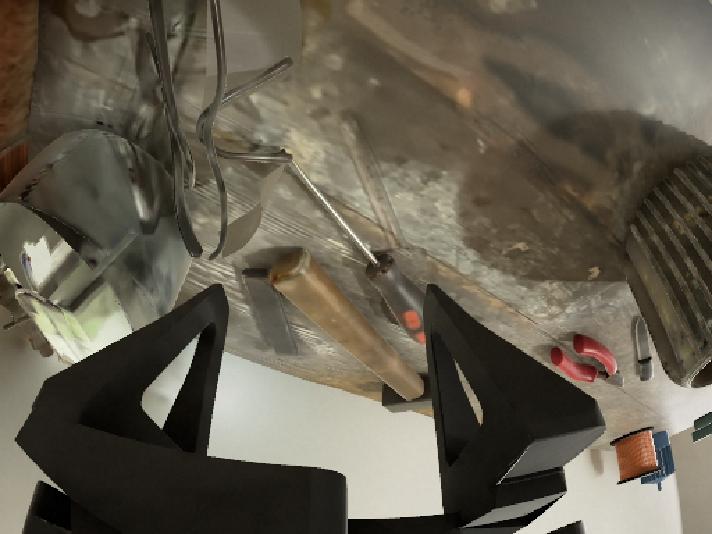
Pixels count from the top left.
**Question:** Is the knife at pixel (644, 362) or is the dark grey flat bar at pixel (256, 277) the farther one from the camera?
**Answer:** the knife

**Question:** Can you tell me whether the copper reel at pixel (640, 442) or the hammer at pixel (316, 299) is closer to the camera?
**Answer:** the hammer

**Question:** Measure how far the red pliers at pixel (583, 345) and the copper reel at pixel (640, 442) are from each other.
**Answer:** 33.3 inches

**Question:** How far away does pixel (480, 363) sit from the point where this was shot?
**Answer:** 2.7 inches

